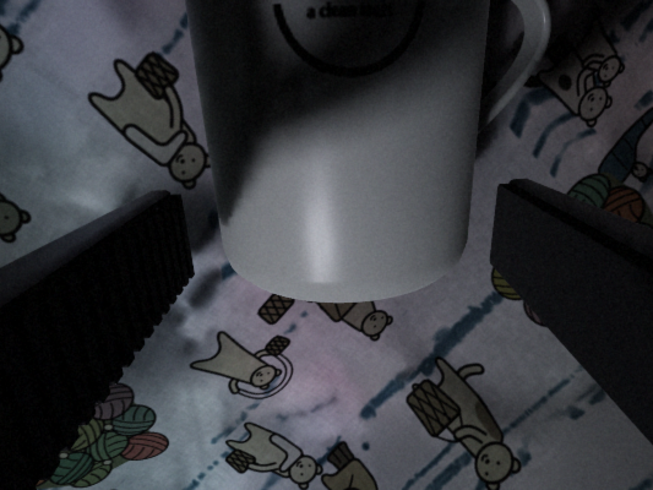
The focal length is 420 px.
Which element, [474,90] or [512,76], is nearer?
[474,90]

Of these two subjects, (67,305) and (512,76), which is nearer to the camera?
(67,305)

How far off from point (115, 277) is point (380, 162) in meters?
0.055

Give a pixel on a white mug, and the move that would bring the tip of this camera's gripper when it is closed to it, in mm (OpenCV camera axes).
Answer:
[315, 121], offset (-6, -18, -24)

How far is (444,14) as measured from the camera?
3.31 inches

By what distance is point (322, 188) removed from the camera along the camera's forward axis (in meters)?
0.092

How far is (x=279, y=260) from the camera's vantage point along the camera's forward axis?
0.102 metres

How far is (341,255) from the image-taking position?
0.097 meters

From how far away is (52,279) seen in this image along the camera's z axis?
5.4 cm

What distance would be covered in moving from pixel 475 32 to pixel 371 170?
0.131 ft

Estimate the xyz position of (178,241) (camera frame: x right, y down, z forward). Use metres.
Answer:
(-0.033, -0.001, 0.093)

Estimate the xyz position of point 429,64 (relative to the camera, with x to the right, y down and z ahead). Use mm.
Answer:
(21, -38, 86)

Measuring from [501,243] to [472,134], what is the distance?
0.096 ft

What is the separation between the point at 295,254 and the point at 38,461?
6.1cm

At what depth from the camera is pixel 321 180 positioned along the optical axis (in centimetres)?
9.1

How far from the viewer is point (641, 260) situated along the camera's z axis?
0.053 meters

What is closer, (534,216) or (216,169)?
(534,216)

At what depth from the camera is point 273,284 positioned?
10.7 centimetres
